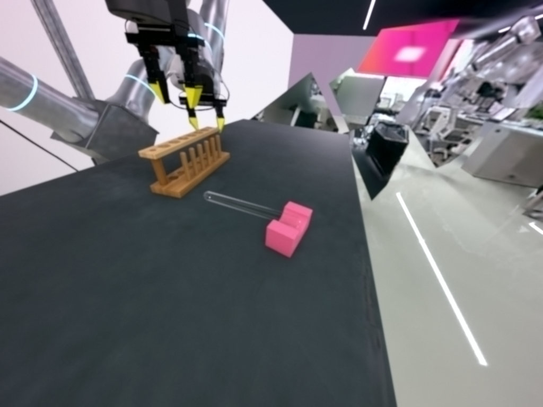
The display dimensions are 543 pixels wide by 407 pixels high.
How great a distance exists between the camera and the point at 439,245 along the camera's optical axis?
135.4 centimetres

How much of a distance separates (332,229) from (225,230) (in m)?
0.187

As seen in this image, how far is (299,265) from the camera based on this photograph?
23.6cm

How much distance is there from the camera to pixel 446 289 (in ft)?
3.430

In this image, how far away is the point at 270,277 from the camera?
0.713ft

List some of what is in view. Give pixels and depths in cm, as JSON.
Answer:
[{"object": "pink holder block", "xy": [288, 236], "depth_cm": 22.6}, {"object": "clear test tube", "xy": [278, 214], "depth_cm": 26.5}, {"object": "wooden test tube rack", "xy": [191, 178], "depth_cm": 37.9}]

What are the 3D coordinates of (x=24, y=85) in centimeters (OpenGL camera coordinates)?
(-68.9, 32.9, -46.8)

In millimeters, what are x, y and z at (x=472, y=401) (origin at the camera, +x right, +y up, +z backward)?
(797, -784, -664)

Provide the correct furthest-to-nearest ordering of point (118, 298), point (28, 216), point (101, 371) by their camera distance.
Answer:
point (28, 216), point (118, 298), point (101, 371)

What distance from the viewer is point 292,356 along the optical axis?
0.156 metres

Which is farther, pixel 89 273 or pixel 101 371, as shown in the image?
pixel 89 273

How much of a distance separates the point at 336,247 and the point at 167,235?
26.6 cm

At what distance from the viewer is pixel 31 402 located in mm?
124

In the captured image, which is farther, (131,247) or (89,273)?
(131,247)

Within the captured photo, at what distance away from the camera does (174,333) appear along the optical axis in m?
0.163

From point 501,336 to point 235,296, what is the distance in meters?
1.502

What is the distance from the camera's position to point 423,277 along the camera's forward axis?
110.3 cm

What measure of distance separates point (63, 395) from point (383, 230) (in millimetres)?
1739
